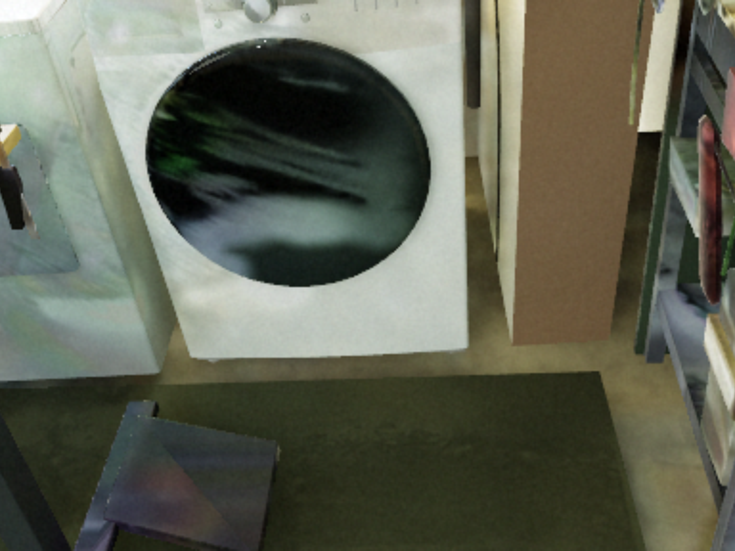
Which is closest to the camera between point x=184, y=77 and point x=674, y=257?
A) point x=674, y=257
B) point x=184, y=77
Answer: B
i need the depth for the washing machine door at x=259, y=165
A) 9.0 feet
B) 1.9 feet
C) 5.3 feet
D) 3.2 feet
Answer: C
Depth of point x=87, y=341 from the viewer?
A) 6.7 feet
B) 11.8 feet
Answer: A
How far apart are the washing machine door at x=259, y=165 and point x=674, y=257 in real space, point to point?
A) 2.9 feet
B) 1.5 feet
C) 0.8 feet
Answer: A
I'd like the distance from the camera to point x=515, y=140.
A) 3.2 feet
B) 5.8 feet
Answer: B
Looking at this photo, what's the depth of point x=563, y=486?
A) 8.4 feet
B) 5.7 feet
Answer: B
